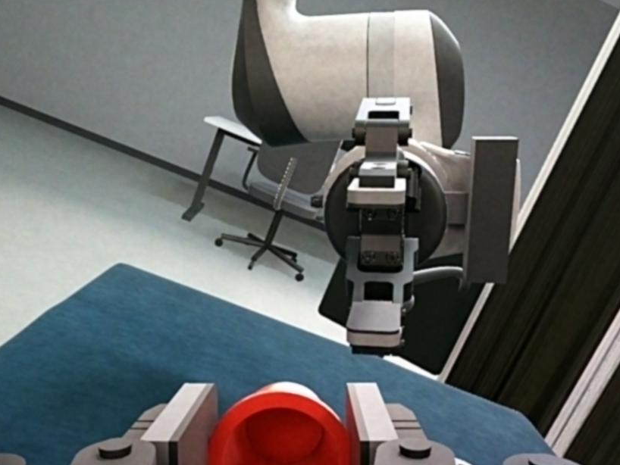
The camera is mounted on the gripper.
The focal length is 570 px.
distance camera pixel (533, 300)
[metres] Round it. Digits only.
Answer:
1.19
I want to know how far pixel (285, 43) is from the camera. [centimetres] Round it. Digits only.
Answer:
44
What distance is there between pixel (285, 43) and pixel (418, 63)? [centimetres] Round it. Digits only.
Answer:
10
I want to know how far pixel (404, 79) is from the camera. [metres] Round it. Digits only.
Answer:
0.42
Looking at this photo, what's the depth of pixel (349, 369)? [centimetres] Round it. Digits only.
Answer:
70
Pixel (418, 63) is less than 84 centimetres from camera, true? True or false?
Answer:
true
